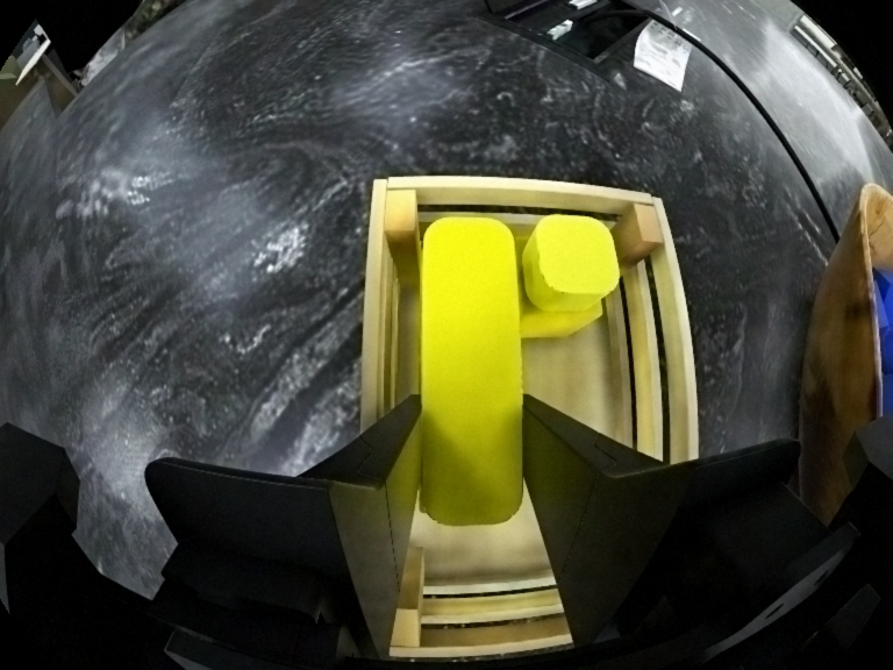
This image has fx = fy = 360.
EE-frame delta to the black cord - 285 millimetres right; 164 millimetres up; 119 millimetres forward
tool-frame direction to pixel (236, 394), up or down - down
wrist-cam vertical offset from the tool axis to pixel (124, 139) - 163 millimetres up
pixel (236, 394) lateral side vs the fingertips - left
